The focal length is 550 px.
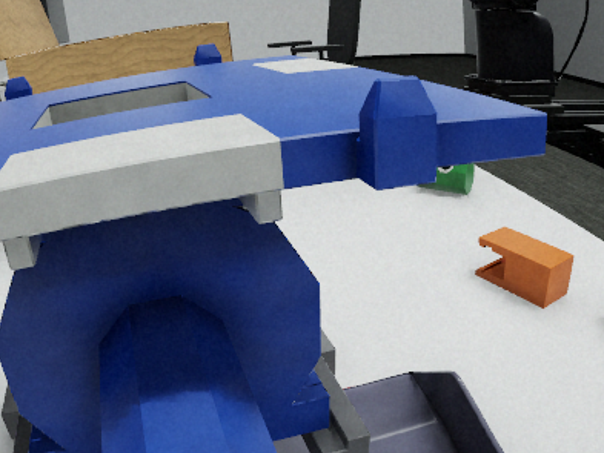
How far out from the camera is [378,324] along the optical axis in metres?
0.249

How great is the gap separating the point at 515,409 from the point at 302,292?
5.07 inches

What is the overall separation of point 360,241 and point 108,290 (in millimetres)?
252

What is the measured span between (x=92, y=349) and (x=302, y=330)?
0.041m

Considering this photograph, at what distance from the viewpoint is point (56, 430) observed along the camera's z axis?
0.327 ft

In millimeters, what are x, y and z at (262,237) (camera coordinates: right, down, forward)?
(-7, 2, 100)

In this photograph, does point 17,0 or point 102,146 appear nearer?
point 102,146

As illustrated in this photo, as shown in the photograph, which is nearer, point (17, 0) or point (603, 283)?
point (603, 283)

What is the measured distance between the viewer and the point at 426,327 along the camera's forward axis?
0.245 meters

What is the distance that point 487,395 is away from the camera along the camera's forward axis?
199 mm

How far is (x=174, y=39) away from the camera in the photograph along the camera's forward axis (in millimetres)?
423

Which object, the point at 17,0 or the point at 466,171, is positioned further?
the point at 17,0

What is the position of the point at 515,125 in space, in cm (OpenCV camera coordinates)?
(2.9, -1.4, 7.0)

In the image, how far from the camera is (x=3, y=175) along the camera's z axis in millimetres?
56

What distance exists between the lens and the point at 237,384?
0.081 metres

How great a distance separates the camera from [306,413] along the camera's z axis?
119 millimetres

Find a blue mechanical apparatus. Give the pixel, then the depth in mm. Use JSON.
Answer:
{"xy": [85, 197], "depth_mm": 55}

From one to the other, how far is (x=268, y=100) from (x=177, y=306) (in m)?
0.039
